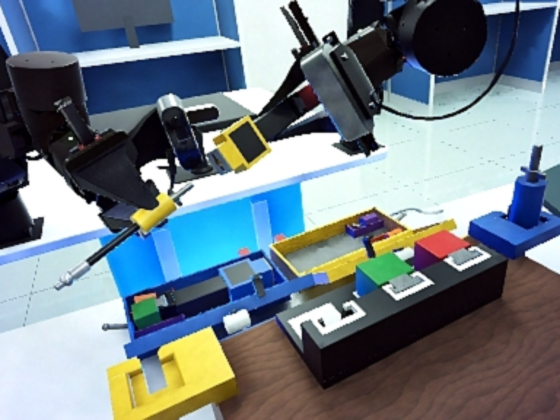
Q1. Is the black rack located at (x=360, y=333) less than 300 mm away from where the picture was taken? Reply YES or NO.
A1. YES

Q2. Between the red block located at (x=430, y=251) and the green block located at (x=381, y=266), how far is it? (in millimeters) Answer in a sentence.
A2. The actual distance between the green block located at (x=381, y=266) and the red block located at (x=430, y=251) is close to 33 mm.

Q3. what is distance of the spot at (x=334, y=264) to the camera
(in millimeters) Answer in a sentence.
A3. The distance between the lens and the spot at (x=334, y=264) is 458 mm.

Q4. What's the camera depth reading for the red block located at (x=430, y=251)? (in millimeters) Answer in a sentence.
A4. Measured from the camera, the red block located at (x=430, y=251) is 245 mm away.

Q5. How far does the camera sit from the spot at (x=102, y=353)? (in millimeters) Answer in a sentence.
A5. In this image, the depth of the spot at (x=102, y=353) is roughly 417 mm.

